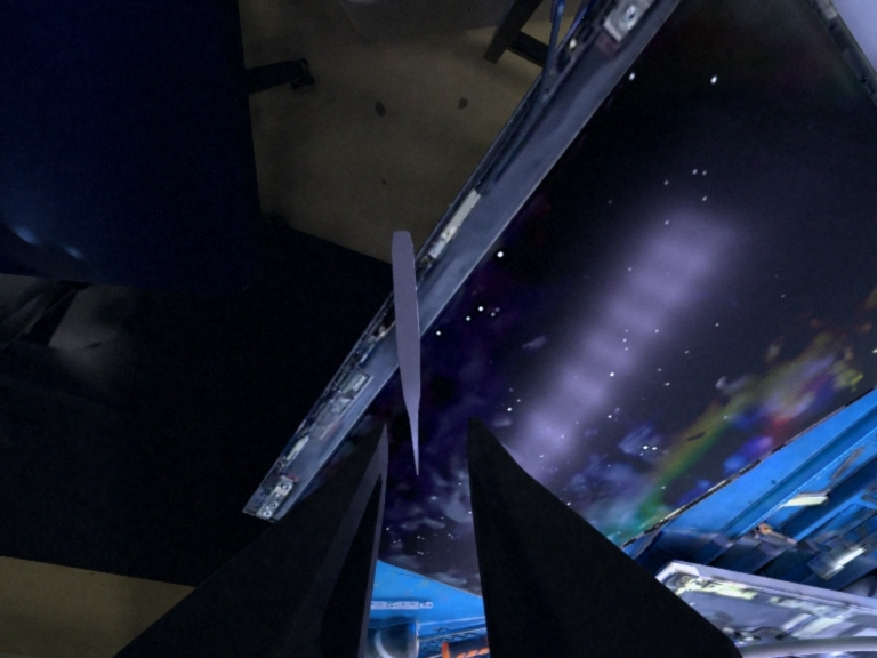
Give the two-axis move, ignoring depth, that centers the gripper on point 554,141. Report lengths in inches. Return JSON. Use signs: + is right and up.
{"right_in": 1.7, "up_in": 3.4}
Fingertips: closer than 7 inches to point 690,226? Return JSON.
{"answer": true}
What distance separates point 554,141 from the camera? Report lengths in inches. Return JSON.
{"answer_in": 4.4}
